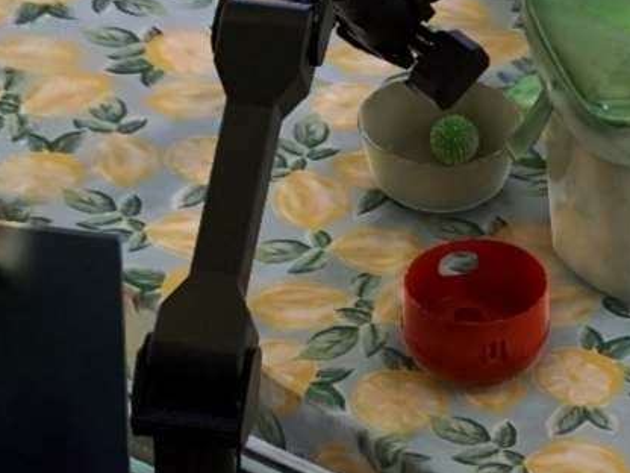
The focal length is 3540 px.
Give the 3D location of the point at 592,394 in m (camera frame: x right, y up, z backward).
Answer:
(0.228, -0.130, -2.900)

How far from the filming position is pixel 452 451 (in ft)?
9.33

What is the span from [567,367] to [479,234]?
0.20 metres

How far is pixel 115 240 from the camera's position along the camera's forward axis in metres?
2.16

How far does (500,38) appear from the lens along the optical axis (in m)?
3.35

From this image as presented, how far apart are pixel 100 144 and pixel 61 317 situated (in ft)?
3.33

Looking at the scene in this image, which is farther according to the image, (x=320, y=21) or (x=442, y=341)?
(x=442, y=341)

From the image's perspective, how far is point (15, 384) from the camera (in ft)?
7.34

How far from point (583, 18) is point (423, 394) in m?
0.34

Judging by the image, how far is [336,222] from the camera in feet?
10.19

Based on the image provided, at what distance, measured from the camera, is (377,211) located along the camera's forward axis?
3.12 meters

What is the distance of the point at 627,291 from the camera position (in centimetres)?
299.3

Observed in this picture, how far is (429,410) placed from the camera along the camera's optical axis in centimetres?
288.7

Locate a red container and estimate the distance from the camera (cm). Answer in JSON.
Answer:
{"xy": [500, 302], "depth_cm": 297.8}

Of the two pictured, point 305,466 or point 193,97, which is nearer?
point 305,466

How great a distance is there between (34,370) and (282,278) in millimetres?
824

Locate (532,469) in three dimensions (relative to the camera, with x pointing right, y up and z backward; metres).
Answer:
(0.174, -0.186, -2.823)
